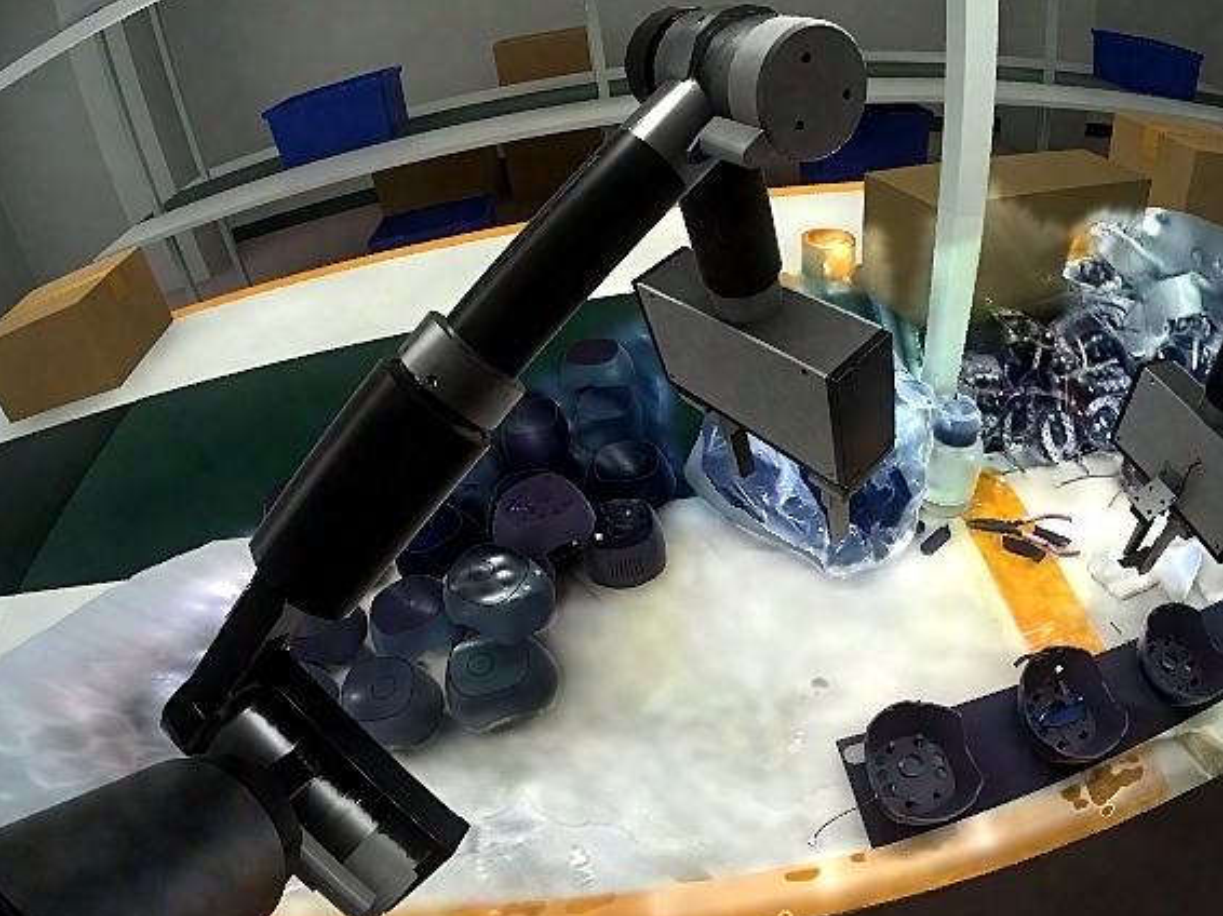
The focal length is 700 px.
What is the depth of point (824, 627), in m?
0.615
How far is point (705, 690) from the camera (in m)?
0.583
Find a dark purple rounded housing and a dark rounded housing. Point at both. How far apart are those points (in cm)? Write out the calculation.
Dark purple rounded housing: pixel (534, 502), depth ≈ 67.0 cm
Dark rounded housing: pixel (904, 735), depth ≈ 51.3 cm
Difference across the image ≈ 36.6 cm
Depth difference = 67.0 − 51.3 = 15.7 cm
Total distance = √(difference across the image² + depth difference²) = √(36.6² + 15.7²) = 39.8 cm
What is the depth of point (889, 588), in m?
0.637
